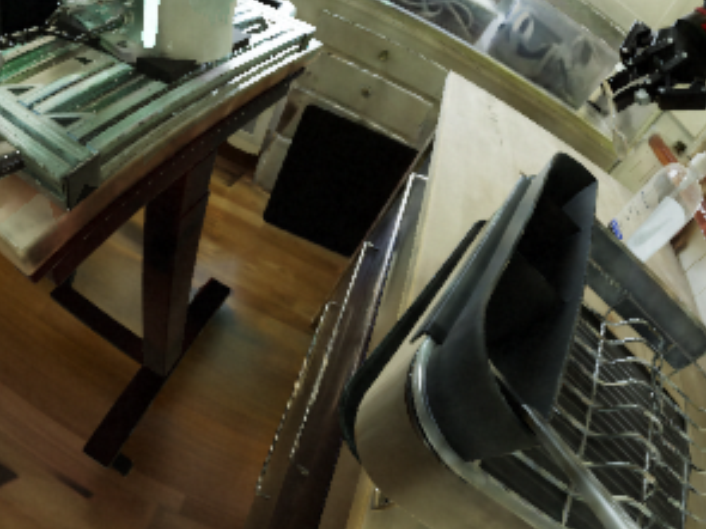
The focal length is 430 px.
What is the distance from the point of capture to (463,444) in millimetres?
166

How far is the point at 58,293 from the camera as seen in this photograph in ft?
3.261

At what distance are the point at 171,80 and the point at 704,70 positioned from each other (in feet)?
1.813

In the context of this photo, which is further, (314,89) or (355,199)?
(355,199)

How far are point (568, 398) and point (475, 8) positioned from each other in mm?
1218

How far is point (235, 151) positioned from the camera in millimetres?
1721

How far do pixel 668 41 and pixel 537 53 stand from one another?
0.984 meters

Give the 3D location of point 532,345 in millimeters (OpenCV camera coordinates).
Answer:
(94, 44, 209)

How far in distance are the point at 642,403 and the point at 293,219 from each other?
1387 mm

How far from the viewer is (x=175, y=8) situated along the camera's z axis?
1.145ft

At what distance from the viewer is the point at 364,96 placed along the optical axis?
1.332 meters

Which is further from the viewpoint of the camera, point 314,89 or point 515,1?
point 314,89

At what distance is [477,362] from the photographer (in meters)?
0.154

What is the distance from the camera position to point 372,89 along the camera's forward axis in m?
1.308

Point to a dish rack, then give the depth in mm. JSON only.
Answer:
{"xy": [424, 482], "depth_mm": 174}

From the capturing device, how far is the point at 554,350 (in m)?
0.189

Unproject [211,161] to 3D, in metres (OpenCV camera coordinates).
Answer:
(-0.203, -0.145, 0.577)
